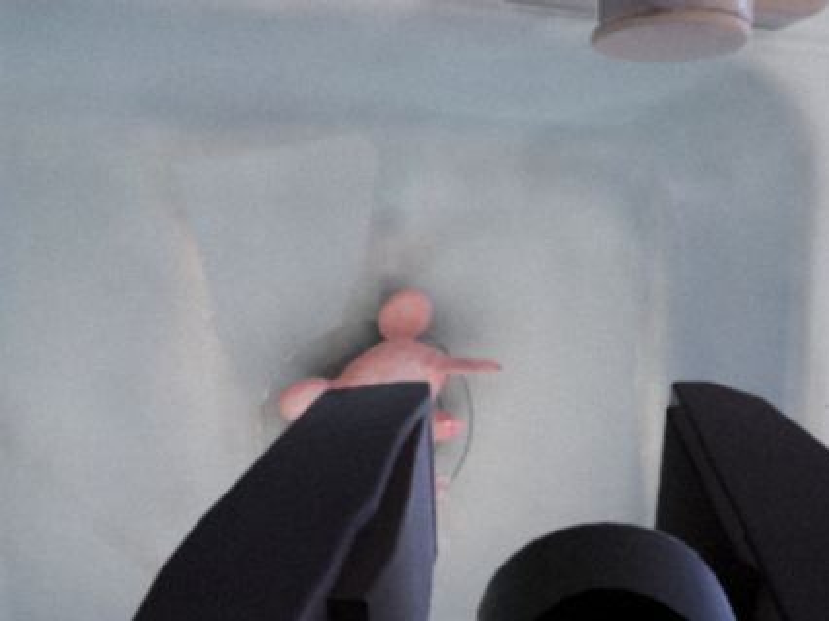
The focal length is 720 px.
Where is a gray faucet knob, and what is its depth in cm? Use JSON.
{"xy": [687, 26], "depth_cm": 9.9}
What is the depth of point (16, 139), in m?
0.161
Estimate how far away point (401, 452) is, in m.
0.070
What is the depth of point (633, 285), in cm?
22.2
